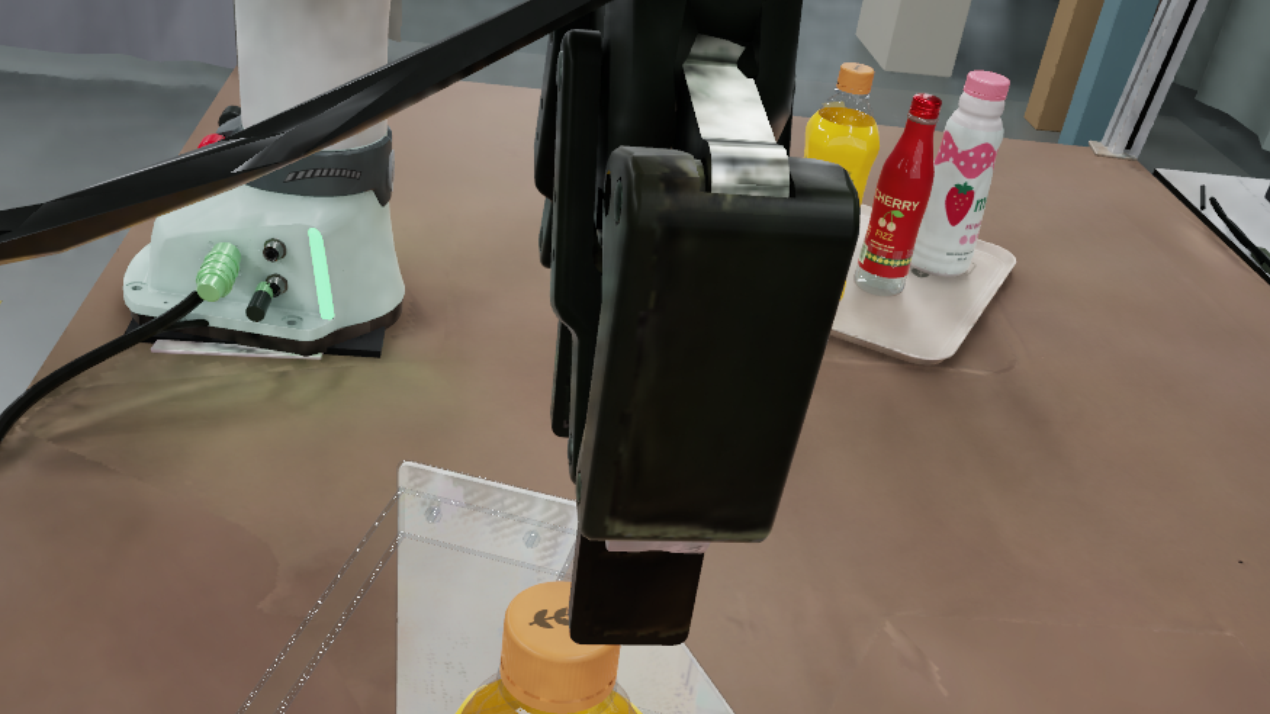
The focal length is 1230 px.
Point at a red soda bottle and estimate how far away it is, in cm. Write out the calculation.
Position in the image: (915, 182)
Edges: (876, 295), (921, 119)
Apparent size = √((921 - 876)² + (295 - 119)²) = 182 px
Physical size ≈ 17.0 cm
Distance from the camera = focal length · physical size / apparent size = 1230 · 17.0 / 182 = 114.9 cm
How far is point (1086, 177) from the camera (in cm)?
156.5
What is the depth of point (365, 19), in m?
0.875
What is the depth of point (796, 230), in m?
0.139
